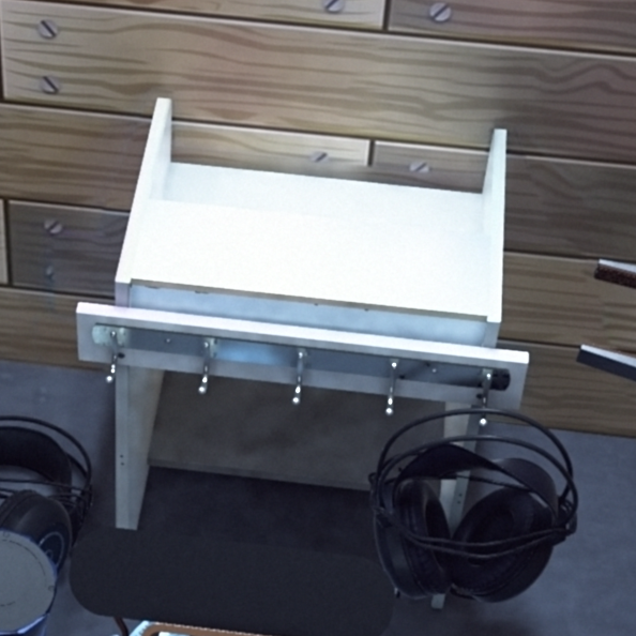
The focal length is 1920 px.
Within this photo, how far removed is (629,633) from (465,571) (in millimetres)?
241

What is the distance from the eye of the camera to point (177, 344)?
1.654 meters

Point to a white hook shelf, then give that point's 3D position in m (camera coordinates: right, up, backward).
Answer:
(305, 330), at (-0.011, -0.011, -1.642)

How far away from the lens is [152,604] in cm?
91.4

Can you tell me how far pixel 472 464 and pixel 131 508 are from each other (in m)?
0.387

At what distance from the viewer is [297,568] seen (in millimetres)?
915

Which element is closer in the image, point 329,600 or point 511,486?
point 329,600

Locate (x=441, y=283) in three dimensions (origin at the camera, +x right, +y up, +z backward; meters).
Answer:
(0.105, 0.030, -1.642)

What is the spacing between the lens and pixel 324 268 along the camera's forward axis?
1.649 meters

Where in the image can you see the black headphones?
(58, 527)

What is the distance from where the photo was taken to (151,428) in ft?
6.550

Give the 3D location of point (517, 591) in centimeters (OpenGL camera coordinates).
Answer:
(18.0, -24.6, -173.5)

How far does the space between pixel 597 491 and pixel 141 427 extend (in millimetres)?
494

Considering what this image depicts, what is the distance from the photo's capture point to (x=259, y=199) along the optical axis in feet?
6.022

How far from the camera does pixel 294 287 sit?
1.630m

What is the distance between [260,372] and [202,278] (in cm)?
10.1

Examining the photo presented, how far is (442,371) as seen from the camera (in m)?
1.643

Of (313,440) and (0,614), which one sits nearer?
(0,614)

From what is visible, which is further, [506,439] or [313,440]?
[313,440]
